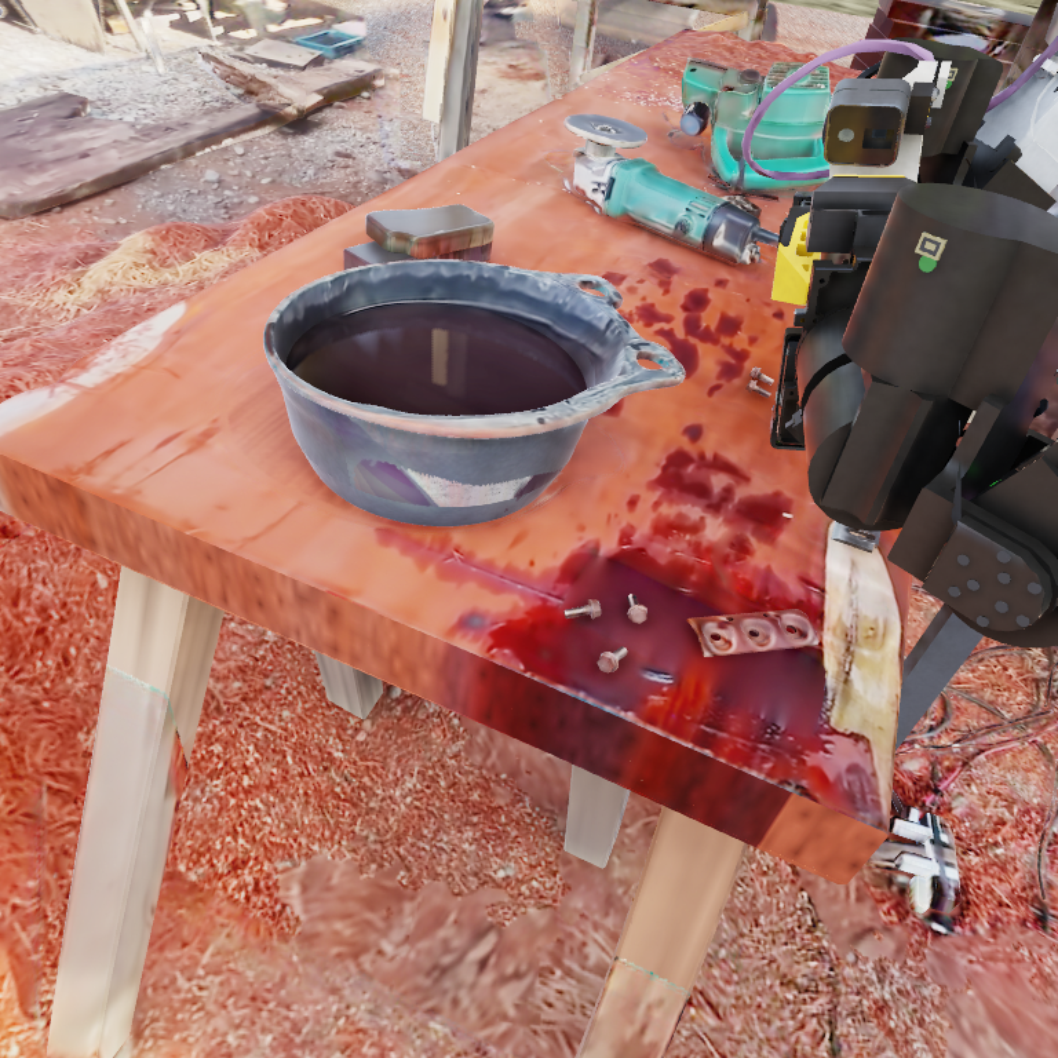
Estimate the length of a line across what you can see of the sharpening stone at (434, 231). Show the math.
Real span ≈ 12.2 cm
Opposite edges: (370, 237), (494, 226)
Apparent span = √((494 - 370)² + (237 - 226)²) = 124 px
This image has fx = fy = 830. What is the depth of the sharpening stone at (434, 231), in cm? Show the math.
Depth = focal length · real span / apparent span = 830 · 12.2 / 124 = 81.7 cm
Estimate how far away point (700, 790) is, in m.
0.47
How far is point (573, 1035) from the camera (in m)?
1.04
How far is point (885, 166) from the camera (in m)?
0.49
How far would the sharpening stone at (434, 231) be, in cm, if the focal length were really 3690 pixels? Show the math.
Depth = focal length · real span / apparent span = 3690 · 12.2 / 124 = 363.0 cm
